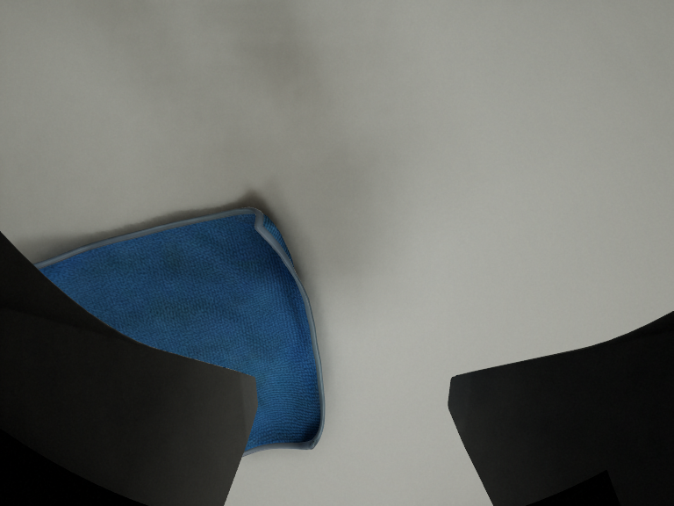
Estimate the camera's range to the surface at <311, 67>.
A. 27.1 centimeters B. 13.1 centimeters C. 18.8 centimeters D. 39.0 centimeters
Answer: C
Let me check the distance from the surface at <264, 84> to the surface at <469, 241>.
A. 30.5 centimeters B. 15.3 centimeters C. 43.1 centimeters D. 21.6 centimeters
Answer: B
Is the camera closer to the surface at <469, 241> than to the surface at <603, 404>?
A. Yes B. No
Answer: B
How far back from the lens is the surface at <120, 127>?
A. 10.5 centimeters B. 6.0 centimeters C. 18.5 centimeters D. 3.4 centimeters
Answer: C
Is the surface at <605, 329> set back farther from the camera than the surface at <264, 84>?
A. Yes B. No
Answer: A
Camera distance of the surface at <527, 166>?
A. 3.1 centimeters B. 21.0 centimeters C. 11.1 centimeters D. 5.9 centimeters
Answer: B
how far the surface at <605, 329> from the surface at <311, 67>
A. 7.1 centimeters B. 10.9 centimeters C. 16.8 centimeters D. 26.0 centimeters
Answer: D
